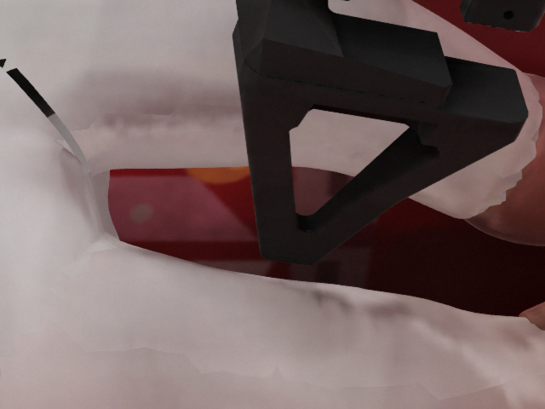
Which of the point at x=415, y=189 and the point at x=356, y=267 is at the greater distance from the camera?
the point at x=356, y=267
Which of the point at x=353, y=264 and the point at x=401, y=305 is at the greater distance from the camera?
the point at x=353, y=264
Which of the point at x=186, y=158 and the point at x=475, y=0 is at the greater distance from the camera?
the point at x=186, y=158
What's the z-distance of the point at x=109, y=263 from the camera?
roughly 44.6 centimetres
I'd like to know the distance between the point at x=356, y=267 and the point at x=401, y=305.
roughly 7.8 centimetres
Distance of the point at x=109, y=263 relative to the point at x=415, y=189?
roughly 7.7 centimetres
